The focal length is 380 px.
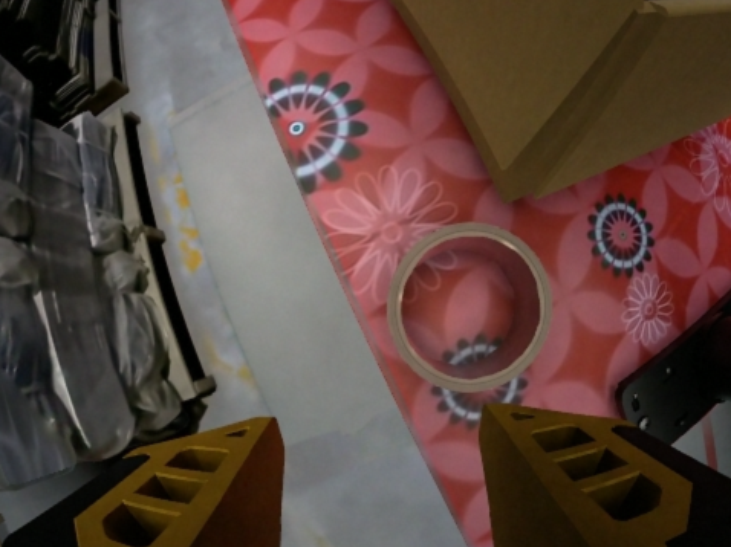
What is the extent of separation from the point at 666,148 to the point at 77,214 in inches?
42.94

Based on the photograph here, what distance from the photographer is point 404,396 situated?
9.36 inches

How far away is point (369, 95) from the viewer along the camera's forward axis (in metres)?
0.257

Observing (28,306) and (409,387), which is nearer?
(409,387)

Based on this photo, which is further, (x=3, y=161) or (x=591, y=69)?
(x=3, y=161)

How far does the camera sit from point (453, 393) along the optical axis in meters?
0.235

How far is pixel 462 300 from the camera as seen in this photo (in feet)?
0.785

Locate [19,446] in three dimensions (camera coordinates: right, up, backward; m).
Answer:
(-0.564, -0.300, -0.387)

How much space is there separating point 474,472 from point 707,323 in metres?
0.205

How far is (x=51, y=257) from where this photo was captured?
62.8cm

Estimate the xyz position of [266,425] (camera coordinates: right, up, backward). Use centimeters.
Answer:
(-2.3, -3.5, -8.0)

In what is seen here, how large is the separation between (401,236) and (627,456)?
0.208 meters

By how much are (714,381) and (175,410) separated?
1.018 m

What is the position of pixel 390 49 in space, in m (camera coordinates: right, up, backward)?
(0.020, 0.175, -0.259)

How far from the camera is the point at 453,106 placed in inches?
9.86

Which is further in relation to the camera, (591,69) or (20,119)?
(20,119)

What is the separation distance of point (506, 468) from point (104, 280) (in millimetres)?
1021

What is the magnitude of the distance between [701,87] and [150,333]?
42.53 inches

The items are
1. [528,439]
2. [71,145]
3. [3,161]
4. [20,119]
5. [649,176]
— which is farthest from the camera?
[71,145]

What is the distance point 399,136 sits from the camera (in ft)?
0.827

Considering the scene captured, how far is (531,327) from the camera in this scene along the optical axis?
7.68 inches

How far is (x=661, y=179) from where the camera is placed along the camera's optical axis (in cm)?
22.9

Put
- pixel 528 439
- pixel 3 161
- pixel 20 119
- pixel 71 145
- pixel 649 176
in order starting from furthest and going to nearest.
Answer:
pixel 71 145, pixel 20 119, pixel 3 161, pixel 649 176, pixel 528 439
